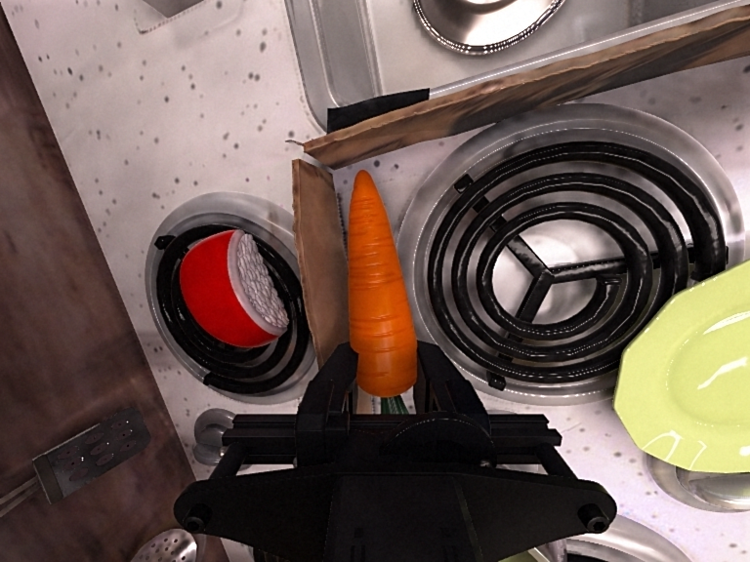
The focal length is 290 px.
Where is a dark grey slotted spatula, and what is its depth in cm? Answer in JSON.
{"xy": [131, 423], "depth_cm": 17.4}
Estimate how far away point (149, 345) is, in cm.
20.3
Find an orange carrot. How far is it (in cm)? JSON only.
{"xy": [391, 322], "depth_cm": 11.1}
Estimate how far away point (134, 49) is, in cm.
14.7
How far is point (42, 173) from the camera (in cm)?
16.6
